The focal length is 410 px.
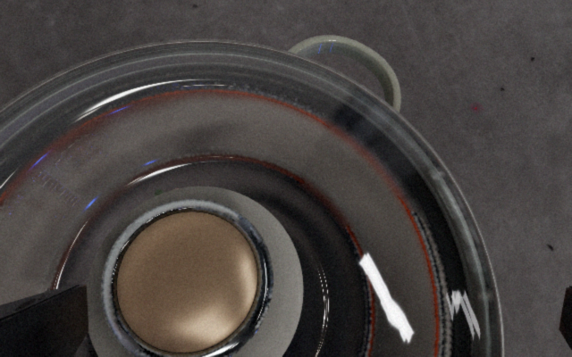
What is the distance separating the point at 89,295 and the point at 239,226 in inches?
2.20

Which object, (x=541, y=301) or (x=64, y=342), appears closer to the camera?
(x=64, y=342)

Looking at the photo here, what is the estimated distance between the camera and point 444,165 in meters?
0.183

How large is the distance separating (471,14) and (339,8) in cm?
13.4

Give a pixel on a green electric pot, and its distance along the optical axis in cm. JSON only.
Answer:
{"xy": [359, 55], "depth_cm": 22.6}

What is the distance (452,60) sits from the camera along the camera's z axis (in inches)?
14.97

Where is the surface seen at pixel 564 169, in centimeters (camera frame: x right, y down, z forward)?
(24.3, -0.8, 35.4)

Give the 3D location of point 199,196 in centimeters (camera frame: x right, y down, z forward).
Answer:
(-3.0, 0.6, 14.1)

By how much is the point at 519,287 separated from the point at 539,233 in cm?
5.1

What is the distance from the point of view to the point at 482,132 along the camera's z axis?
14.06 inches

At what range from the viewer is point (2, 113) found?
16.9 centimetres

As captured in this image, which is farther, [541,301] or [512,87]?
[512,87]

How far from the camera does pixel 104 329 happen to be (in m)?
0.124

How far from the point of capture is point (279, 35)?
14.49 inches

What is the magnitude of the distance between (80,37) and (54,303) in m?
0.342

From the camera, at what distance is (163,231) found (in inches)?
4.30

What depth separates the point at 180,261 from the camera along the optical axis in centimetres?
10.6

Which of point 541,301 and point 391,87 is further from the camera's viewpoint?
point 541,301
